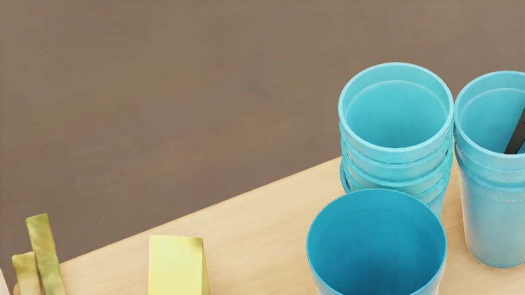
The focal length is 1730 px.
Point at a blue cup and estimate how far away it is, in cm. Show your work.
Location: (402, 128)
Edge pixels: (338, 113), (453, 113)
Size in pixels = 453 - 338 = 115 px
Real size ~ 7.5 cm
Distance = focal length * real size / size in pixels = 1730 * 7.5 / 115 = 112.8 cm
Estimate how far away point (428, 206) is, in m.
1.174
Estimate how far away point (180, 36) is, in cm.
273.9
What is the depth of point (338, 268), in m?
1.187
